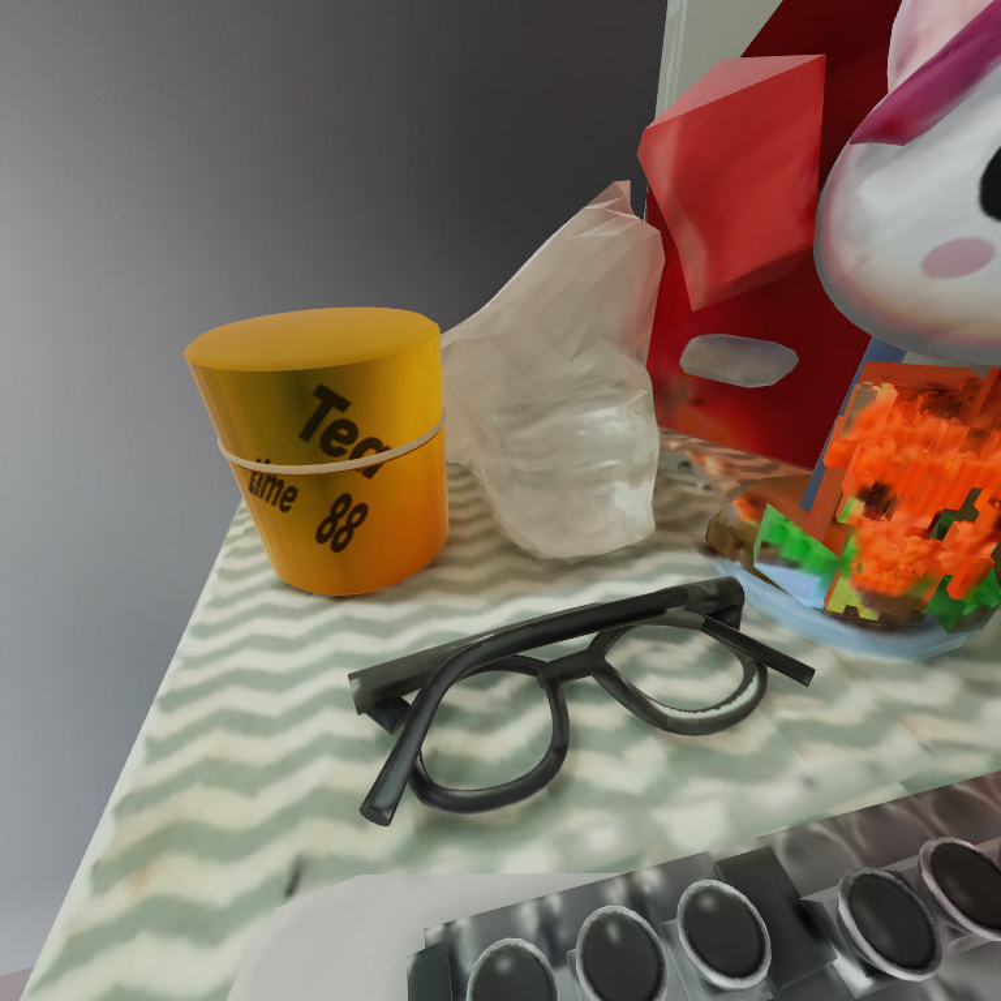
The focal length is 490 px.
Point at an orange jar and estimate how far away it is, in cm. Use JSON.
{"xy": [385, 516], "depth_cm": 20.3}
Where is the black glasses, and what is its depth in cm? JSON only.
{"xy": [720, 606], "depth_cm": 18.2}
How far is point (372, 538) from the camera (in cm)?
20.5
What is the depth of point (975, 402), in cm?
13.9
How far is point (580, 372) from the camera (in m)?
0.24
